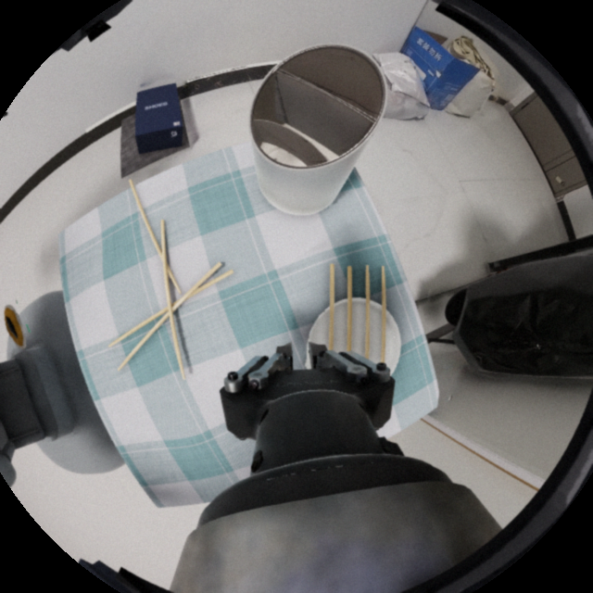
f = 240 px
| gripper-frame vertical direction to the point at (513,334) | down |
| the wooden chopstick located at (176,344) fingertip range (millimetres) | 140 |
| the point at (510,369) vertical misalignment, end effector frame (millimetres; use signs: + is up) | -76 |
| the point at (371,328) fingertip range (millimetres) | 105 |
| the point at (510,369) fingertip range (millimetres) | 360 |
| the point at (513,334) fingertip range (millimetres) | 330 |
